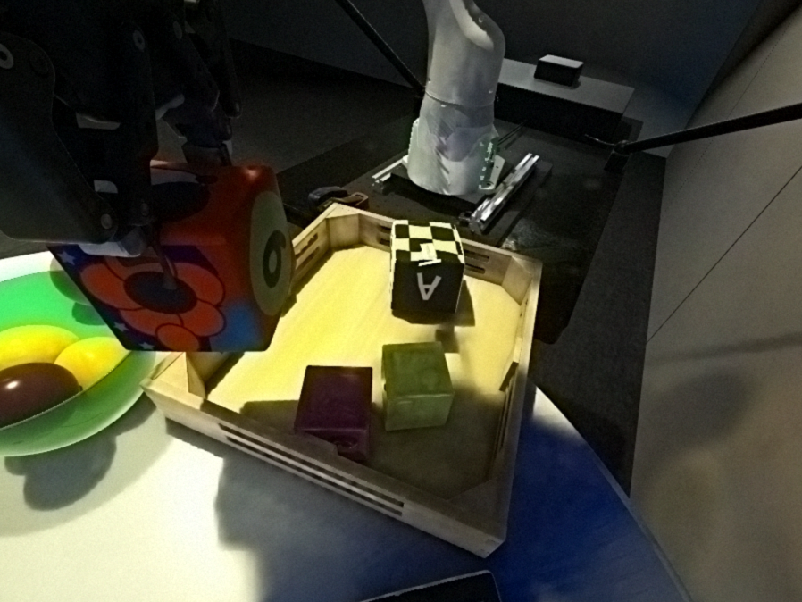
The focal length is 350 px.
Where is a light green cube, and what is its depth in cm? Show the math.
Pixel: (407, 372)
Edge pixels: (414, 343), (420, 427)
Size in pixels = √((420 - 414)² + (427 - 343)²) = 84 px
Real size ≈ 7.4 cm
Distance from the camera = focal length × real size / size in pixels = 350 × 7.4 / 84 = 30.8 cm
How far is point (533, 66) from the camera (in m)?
1.233
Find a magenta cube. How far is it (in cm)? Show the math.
Pixel: (341, 416)
Edge pixels: (297, 409), (371, 413)
Size in pixels = √((371 - 297)² + (413 - 409)²) = 74 px
Real size ≈ 5.4 cm
Distance from the camera = focal length × real size / size in pixels = 350 × 5.4 / 74 = 25.5 cm
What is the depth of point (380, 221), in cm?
46.1
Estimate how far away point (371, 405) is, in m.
0.324
